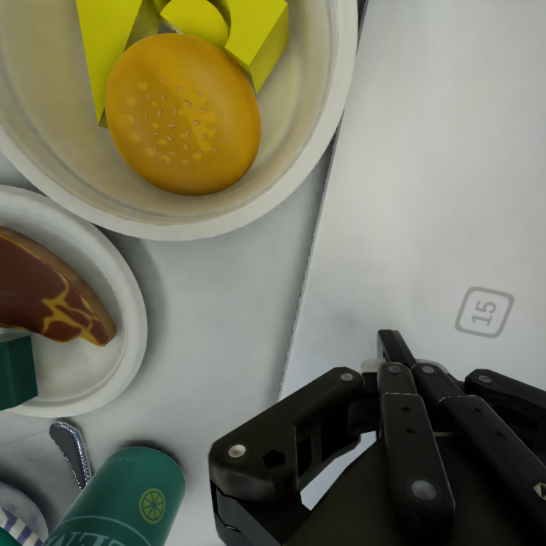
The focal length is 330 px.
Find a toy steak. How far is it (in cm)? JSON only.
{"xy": [41, 279], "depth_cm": 19.5}
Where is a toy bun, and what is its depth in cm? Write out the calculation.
Pixel: (193, 147)
Edge pixels: (105, 114), (260, 114)
Size in the image = 260 - 105 = 155 px
Actual size: about 6.7 cm
Depth = focal length * actual size / size in the image = 330 * 6.7 / 155 = 14.3 cm
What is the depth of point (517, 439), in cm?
8.2
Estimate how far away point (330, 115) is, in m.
0.131
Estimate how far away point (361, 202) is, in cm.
18.1
